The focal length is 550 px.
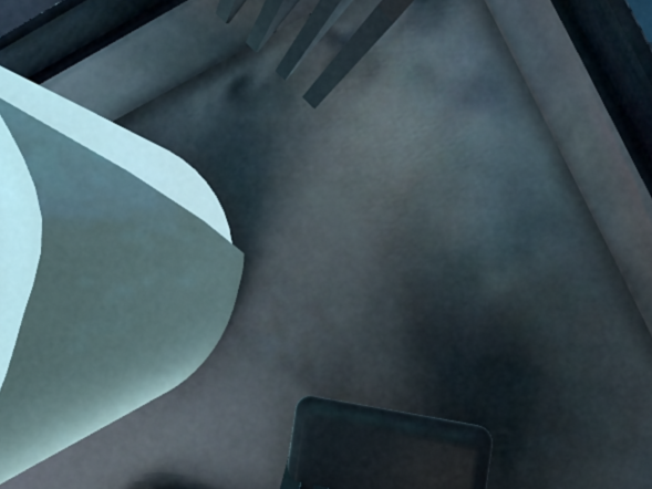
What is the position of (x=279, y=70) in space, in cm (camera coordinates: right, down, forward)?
(-0.8, -3.2, 10.1)

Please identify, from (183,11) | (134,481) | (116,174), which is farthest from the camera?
(134,481)

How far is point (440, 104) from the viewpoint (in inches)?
5.09

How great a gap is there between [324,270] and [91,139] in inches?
2.56

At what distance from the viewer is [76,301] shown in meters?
0.07

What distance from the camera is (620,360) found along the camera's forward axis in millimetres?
121

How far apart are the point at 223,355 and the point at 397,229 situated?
5.3 centimetres

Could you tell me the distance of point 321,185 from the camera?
0.13 m

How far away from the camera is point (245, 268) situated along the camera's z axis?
13.6cm

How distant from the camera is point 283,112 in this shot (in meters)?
0.14

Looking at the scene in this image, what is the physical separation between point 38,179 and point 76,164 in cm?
1.1

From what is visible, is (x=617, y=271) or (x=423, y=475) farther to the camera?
(x=617, y=271)

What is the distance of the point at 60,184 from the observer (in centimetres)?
6.2

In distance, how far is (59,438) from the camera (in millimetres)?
79

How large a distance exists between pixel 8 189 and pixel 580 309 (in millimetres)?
113

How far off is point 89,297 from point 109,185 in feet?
0.05

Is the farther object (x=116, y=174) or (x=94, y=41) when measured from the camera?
(x=94, y=41)

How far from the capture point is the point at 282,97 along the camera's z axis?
135mm

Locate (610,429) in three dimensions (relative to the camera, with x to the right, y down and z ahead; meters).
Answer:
(0.063, 0.041, 0.121)

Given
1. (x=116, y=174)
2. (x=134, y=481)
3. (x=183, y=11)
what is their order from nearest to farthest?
(x=116, y=174)
(x=183, y=11)
(x=134, y=481)

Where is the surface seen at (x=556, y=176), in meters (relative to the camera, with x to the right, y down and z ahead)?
(0.052, -0.016, 0.125)

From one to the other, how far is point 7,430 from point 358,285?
0.270 feet

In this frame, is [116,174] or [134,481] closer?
[116,174]
